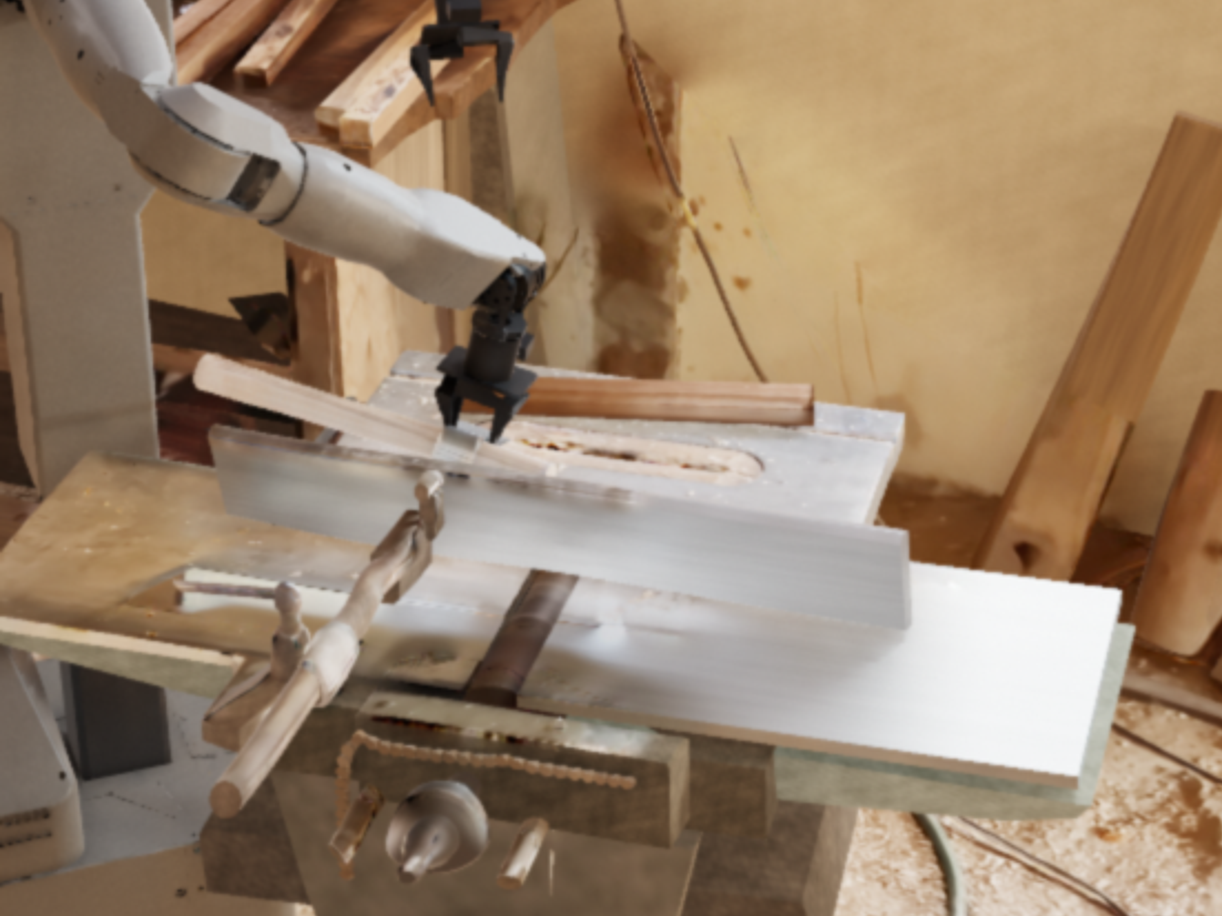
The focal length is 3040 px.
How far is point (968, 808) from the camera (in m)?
3.106
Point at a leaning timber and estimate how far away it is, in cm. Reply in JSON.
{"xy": [1041, 542], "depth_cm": 487.3}
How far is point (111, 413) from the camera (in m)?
3.846
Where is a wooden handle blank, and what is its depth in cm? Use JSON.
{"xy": [695, 402], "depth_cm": 366.1}
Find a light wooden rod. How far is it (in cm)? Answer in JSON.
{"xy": [313, 400], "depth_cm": 349.0}
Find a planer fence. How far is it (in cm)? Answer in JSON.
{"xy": [622, 546], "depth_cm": 330.8}
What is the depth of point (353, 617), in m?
3.119
